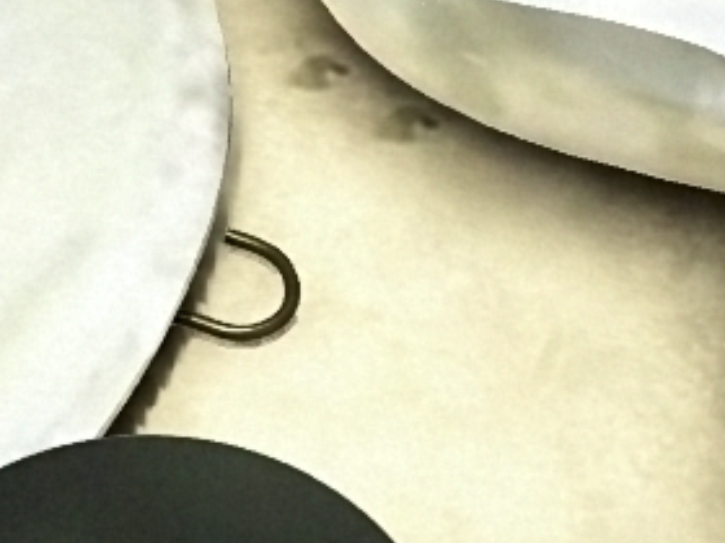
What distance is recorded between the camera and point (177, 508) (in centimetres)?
14.7

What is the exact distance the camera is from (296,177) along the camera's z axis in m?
0.34

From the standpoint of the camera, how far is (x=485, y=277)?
0.32 metres

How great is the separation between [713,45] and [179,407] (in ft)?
0.34

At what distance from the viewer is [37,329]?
281 millimetres

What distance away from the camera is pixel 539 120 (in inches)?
12.85

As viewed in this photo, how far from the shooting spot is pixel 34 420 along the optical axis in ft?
0.89

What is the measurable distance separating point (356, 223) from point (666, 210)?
2.35 inches

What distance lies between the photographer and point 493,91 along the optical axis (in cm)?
32.3

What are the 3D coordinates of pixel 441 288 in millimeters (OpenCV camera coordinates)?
(14, 3, 319)

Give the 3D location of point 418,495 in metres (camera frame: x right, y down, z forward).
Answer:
(0.009, 0.037, 0.286)

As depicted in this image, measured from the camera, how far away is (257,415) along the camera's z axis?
295mm
